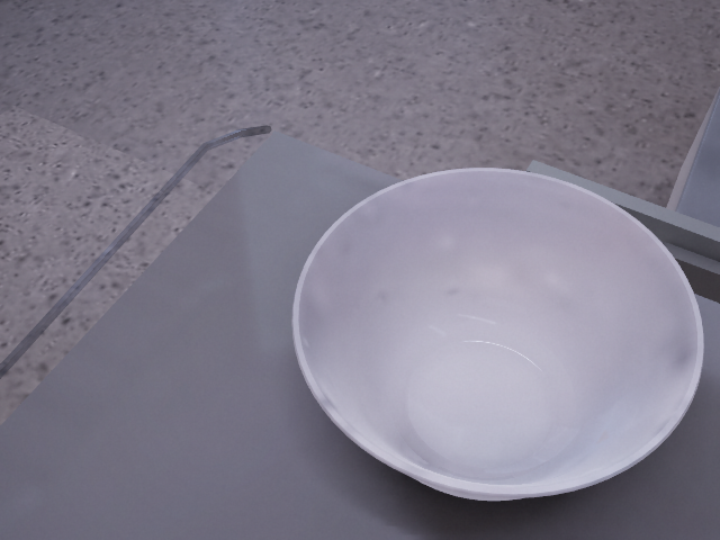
Please give distance of point column 611, row 354 from the white bowl at column 422, row 304. No need to be exact.
Answer:
About 7 cm
point column 596, row 361 or point column 470, row 63 nearer to camera
Answer:
Point column 596, row 361
camera to the white bowl at column 422, row 304 distance pls
No need to be exact.
Answer:
About 32 cm
Checking: how far is point column 349, row 186 from point column 596, row 361? No need to be exact.
Answer:
About 15 cm
How much farther into the scene does point column 127, row 133 lie than point column 438, row 538? No need to be exact.
Answer:
About 147 cm
Point column 37, row 258 is how far from the camera? No need to be exact.
Answer:
About 154 cm
Tell me how far into the scene point column 349, row 186 sits, measured from the camera. No need to be exact.
Answer:
About 40 cm
Please tell me the depth of point column 611, row 354 as seen from the camera. No need to be exact.
Answer:
About 29 cm
